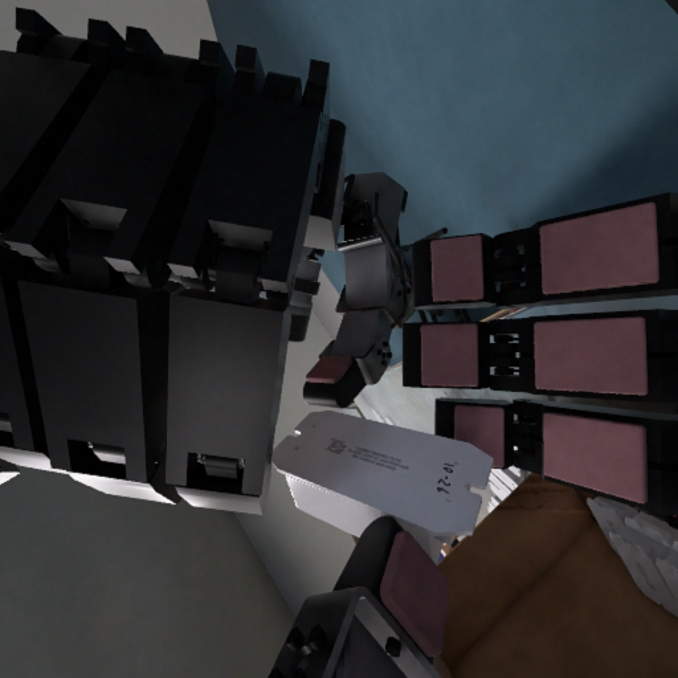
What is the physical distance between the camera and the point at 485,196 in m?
1.279

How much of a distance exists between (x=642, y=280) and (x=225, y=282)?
0.391ft

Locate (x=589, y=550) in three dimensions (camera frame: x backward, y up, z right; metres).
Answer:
(-0.416, -0.262, 0.311)

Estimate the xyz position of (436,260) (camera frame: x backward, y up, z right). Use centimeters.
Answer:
(-12.7, 3.0, 3.7)

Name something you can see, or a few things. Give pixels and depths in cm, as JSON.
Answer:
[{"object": "white component", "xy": [384, 472], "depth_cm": 12.3}]

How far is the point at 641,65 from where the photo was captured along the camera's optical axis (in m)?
0.716

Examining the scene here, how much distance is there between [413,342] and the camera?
13.3 cm

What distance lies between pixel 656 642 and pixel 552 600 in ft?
0.312

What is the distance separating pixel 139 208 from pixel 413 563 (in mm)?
116

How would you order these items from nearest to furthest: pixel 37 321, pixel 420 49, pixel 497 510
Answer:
pixel 37 321
pixel 497 510
pixel 420 49

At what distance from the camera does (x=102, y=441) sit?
0.310ft

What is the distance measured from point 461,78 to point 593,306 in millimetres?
1178

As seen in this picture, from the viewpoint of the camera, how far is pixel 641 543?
12.58 inches

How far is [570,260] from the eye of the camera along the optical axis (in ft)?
0.360

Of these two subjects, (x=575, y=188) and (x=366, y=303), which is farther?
(x=575, y=188)

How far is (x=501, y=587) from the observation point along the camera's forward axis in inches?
16.30

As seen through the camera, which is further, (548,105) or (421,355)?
(548,105)

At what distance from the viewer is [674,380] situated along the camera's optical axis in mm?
101
